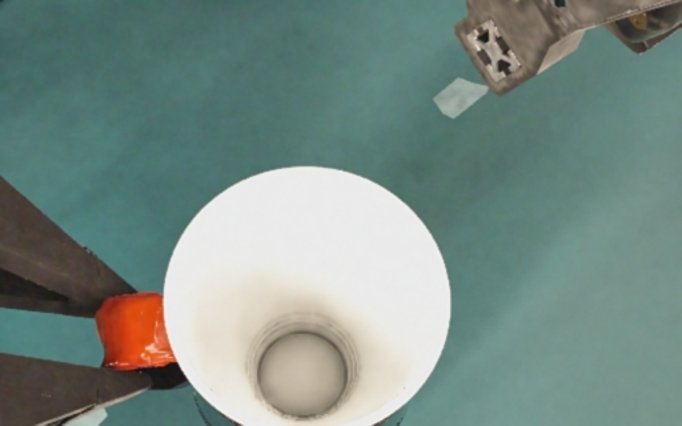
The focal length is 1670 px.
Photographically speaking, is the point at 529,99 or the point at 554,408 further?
the point at 529,99

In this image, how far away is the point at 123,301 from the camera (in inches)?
19.36

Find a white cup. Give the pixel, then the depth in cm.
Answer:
(313, 345), 54.6 cm

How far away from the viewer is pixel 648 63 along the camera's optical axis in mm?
651

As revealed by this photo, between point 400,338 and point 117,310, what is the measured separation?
3.39 inches

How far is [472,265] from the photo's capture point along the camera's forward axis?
0.62 metres

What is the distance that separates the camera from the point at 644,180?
63.2cm

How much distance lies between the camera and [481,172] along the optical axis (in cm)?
63.5

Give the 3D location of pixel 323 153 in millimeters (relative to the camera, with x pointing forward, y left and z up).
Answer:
(639, 7, 23)

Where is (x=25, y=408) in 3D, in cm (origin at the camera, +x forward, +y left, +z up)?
(44.2, 8.3, -5.2)

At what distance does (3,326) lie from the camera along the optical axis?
61.5 centimetres

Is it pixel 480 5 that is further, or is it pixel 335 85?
pixel 335 85

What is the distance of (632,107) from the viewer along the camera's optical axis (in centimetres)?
64.4

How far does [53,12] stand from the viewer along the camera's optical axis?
0.67 meters

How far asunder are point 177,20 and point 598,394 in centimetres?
22.1

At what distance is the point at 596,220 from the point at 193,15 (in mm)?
178

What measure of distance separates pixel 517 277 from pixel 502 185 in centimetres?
3.7

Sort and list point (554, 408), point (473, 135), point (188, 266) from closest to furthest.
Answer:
point (188, 266) → point (554, 408) → point (473, 135)
